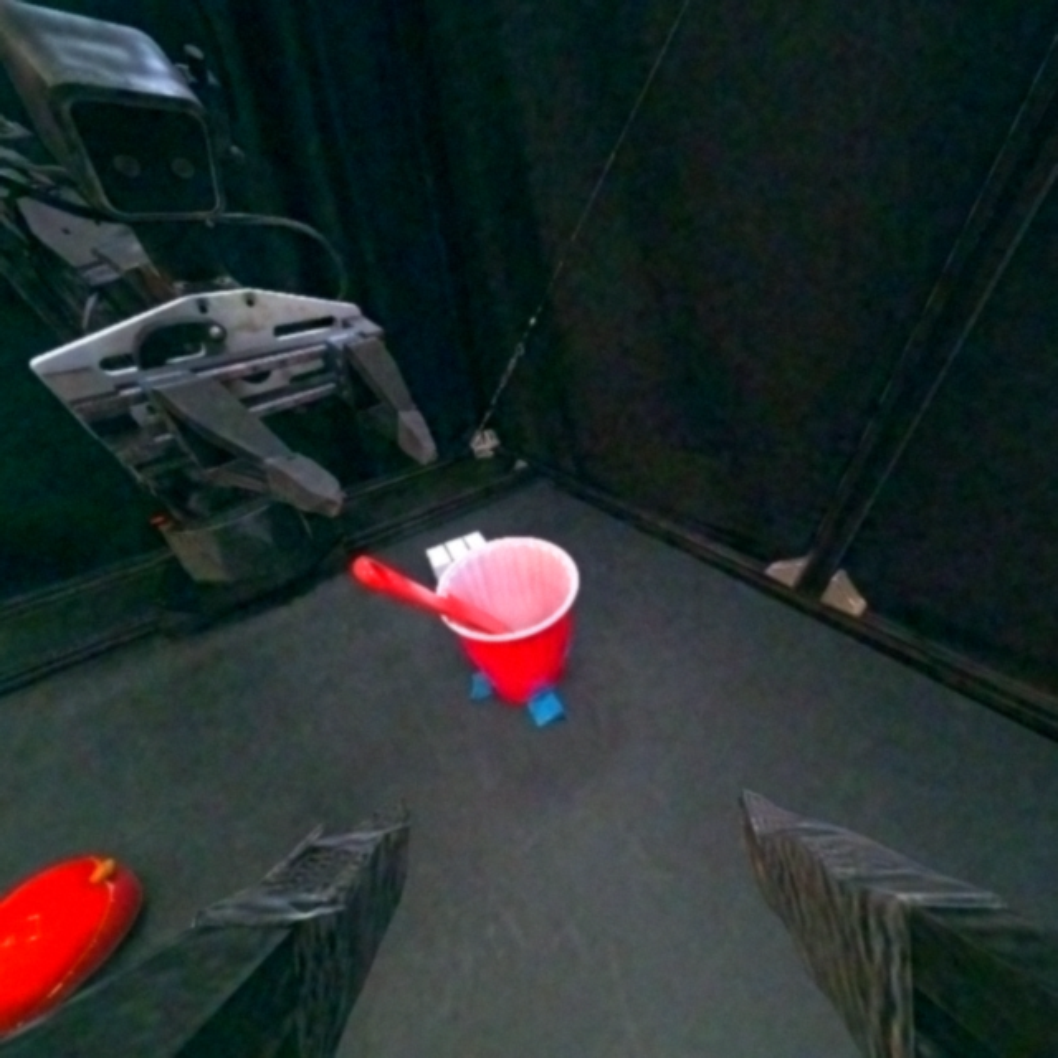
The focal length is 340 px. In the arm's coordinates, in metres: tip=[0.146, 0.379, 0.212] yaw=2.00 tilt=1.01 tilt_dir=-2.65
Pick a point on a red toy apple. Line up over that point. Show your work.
Red toy apple: pixel (68, 905)
Spot straight below the gripper: (578, 938)
Gap right in the image ≈ -0.248 m
Gap up in the image ≈ 0.008 m
Image right, in the arm's axes = (cos(yaw), sin(yaw)) = (cos(2.00), sin(2.00)) = (-0.416, 0.909)
Image up, in the arm's axes = (-sin(yaw), cos(yaw)) = (-0.909, -0.416)
Move = gap right · image right + gap up · image up = -0.248 · (-0.416, 0.909) + 0.008 · (-0.909, -0.416) = (0.096, -0.229) m
Target = tip + move = (0.146, 0.379) + (0.096, -0.229) = (0.242, 0.150) m
Length of the move = √(0.096² + (-0.229)²) = 0.248 m
Lined up already (within 0.02 m)? 0.248 ≥ 0.02, so no
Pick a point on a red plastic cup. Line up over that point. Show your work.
Red plastic cup: pixel (528, 576)
Spot straight below the gripper: (578, 938)
Gap right in the image ≈ -0.019 m
Gap up in the image ≈ 0.194 m
Image right, in the arm's axes = (cos(yaw), sin(yaw)) = (cos(2.00), sin(2.00)) = (-0.416, 0.909)
Image up, in the arm's axes = (-sin(yaw), cos(yaw)) = (-0.909, -0.416)
Move = gap right · image right + gap up · image up = -0.019 · (-0.416, 0.909) + 0.194 · (-0.909, -0.416) = (-0.168, -0.098) m
Target = tip + move = (0.146, 0.379) + (-0.168, -0.098) = (-0.022, 0.281) m
Length of the move = √((-0.168)² + (-0.098)²) = 0.194 m
Lined up already (within 0.02 m)? 0.194 ≥ 0.02, so no
